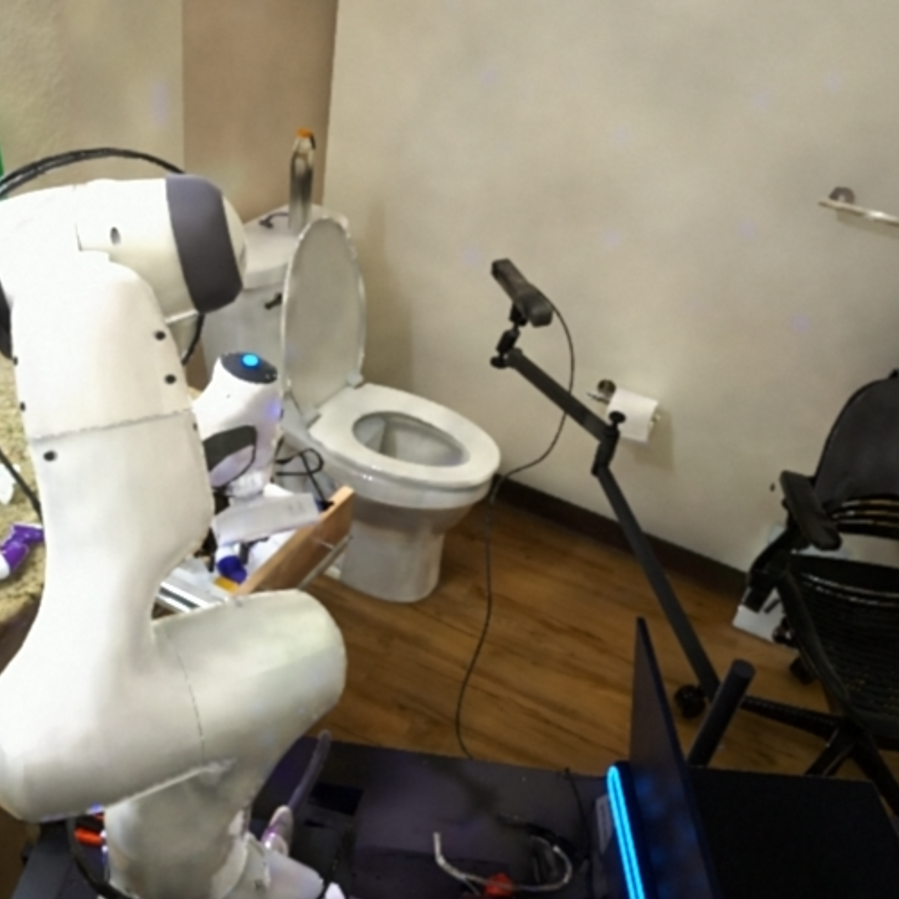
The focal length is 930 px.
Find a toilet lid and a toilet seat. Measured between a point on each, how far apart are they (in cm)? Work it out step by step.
Toilet lid: at (321, 271), depth ≈ 214.1 cm
Toilet seat: at (335, 422), depth ≈ 222.6 cm
Offset in the image plane ≈ 34.3 cm
Depth offset = 222.6 − 214.1 = 8.5 cm
Total distance = √(offset in the image plane² + depth offset²) = √(34.3² + 8.5²) = 35.3 cm
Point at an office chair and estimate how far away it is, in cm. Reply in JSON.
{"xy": [869, 427], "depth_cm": 176.3}
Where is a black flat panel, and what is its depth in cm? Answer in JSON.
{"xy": [732, 892], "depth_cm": 87.5}
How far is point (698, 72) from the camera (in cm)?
196.9
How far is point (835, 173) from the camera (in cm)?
194.7
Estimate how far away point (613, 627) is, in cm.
240.4
